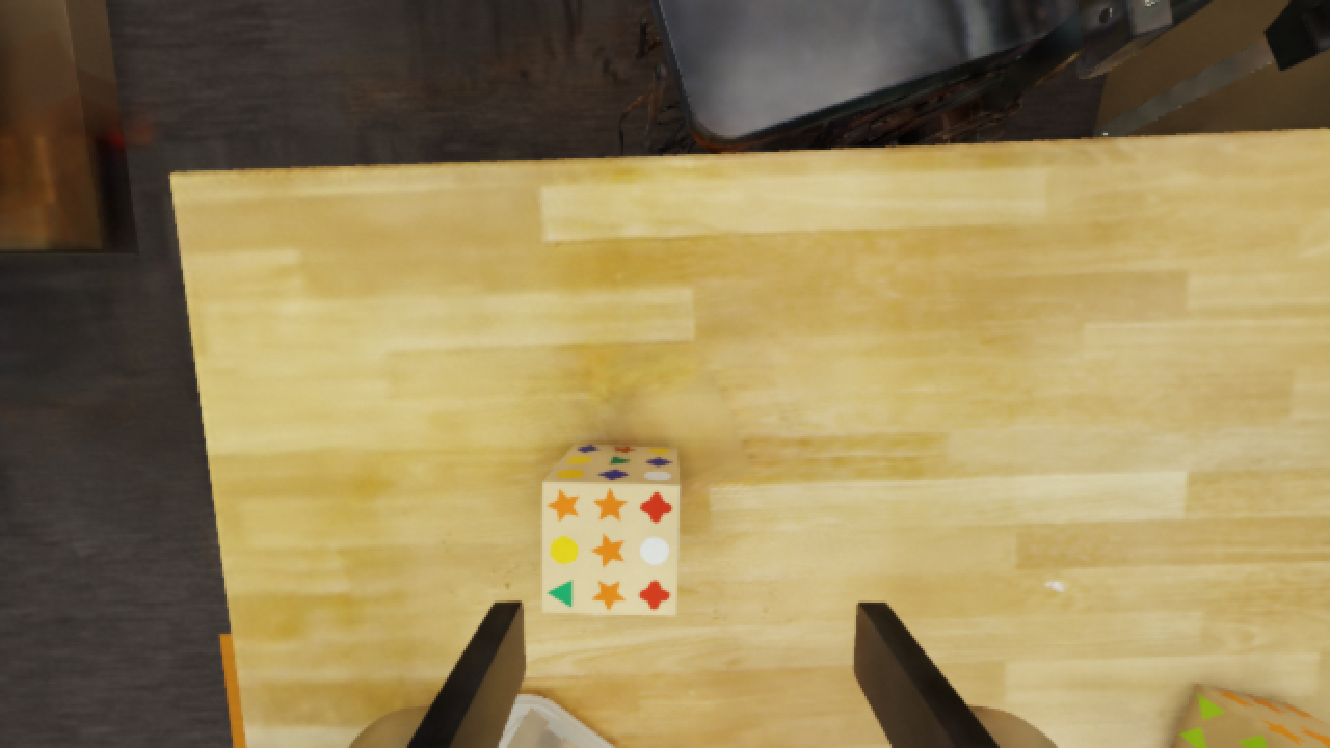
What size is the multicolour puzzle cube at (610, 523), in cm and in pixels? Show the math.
True size ≈ 7.6 cm
Edges: (610, 444), (610, 614)
Apparent size = 614 − 444 = 170 px
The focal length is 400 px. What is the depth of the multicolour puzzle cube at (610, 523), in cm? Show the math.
Distance = focal length × true size / apparent size = 400 × 7.6 / 170 = 17.9 cm
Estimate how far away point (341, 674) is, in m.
0.229
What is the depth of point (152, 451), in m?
0.972
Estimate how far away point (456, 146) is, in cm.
90.6
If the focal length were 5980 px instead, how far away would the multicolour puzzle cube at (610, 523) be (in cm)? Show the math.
Distance = focal length × true size / apparent size = 5980 × 7.6 / 170 = 267.3 cm
